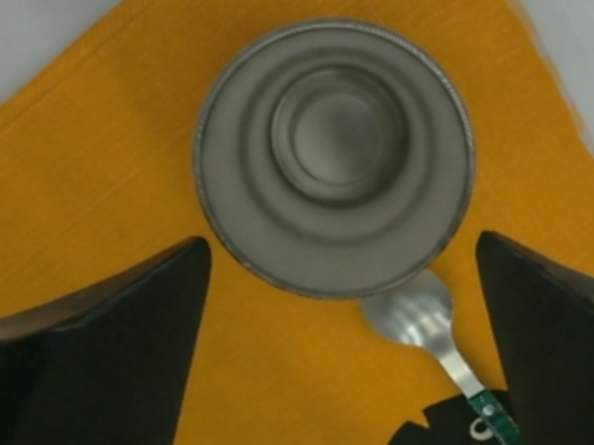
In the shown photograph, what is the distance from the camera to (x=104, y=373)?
0.092 meters

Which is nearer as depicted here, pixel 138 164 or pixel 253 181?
pixel 253 181

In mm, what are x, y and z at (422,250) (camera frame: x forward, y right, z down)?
(131, 40, 9)

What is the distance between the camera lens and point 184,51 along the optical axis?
0.651 ft

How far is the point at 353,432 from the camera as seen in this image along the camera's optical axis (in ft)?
0.803

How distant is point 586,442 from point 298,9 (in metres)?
0.180

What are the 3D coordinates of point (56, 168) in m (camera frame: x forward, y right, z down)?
(0.219, -0.103, -0.024)

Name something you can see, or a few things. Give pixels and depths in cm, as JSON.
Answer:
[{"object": "spoon", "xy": [407, 323], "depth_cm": 22.1}]

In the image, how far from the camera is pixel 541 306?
0.096 meters

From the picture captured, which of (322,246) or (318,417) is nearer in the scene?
(322,246)

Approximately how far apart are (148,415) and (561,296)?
0.319ft

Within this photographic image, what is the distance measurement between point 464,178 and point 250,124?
80 mm

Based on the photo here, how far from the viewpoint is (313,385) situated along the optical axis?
0.239 meters

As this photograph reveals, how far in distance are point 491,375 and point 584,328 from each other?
173 millimetres

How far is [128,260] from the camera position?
22.8cm

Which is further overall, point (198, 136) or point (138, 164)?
point (138, 164)

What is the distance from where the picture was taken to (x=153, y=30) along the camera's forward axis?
0.650 feet

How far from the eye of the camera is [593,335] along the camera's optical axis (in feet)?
0.245
